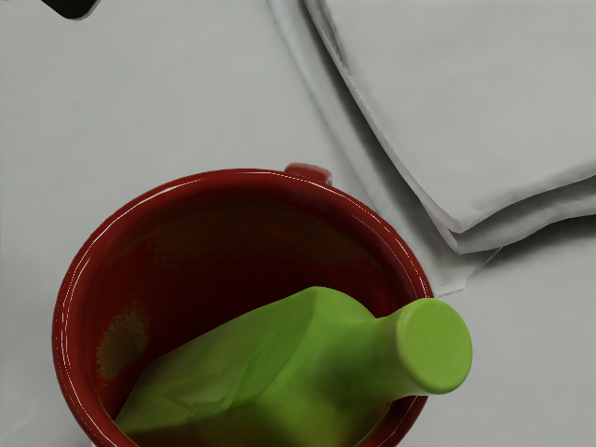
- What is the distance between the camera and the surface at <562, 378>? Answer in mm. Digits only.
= 451
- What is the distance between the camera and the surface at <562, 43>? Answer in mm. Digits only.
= 494
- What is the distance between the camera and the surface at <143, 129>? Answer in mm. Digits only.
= 496
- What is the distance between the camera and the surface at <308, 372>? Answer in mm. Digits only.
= 350
